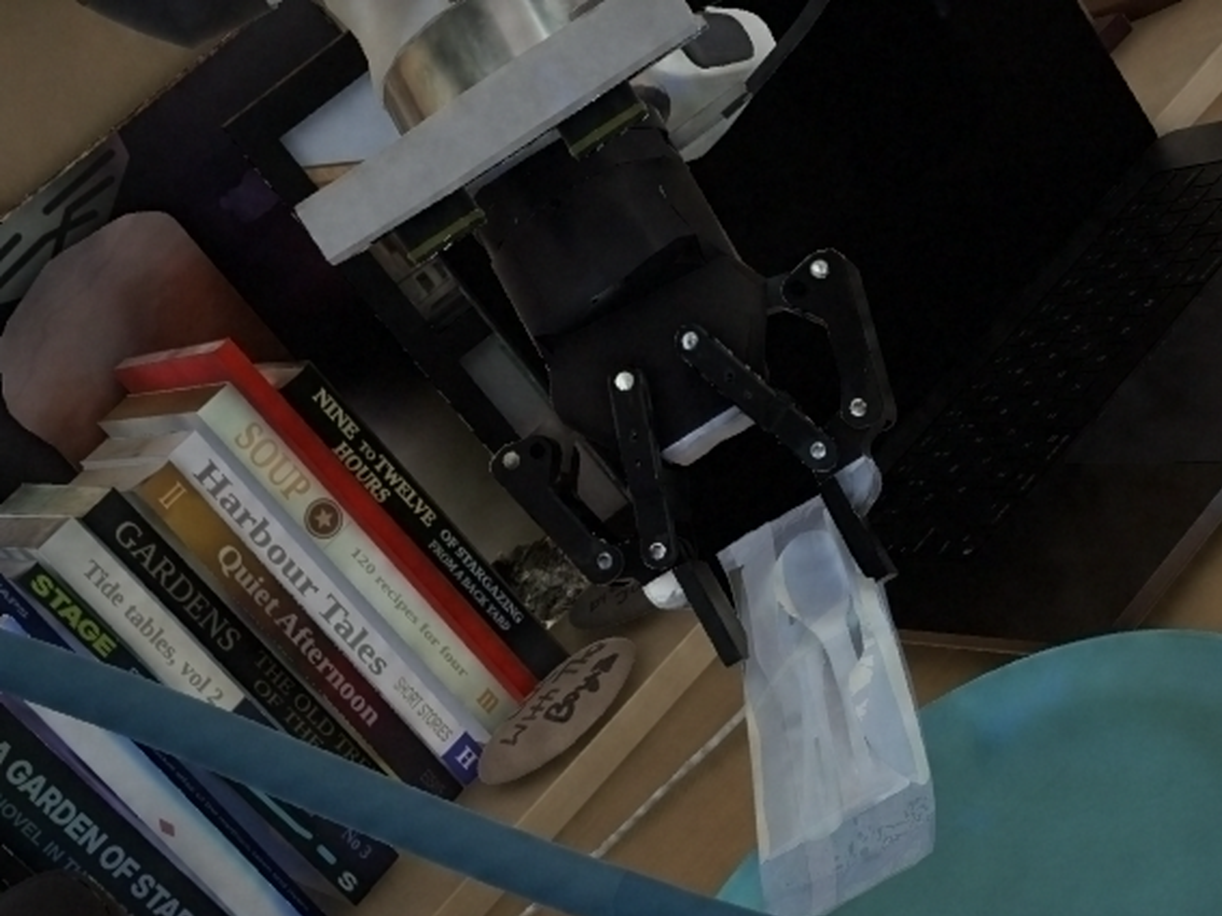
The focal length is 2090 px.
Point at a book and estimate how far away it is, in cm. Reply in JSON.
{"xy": [289, 623], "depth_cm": 90.5}
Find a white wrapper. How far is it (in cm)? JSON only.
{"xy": [837, 658], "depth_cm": 65.3}
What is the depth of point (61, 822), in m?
0.85
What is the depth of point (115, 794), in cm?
86.9
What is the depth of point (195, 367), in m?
0.91
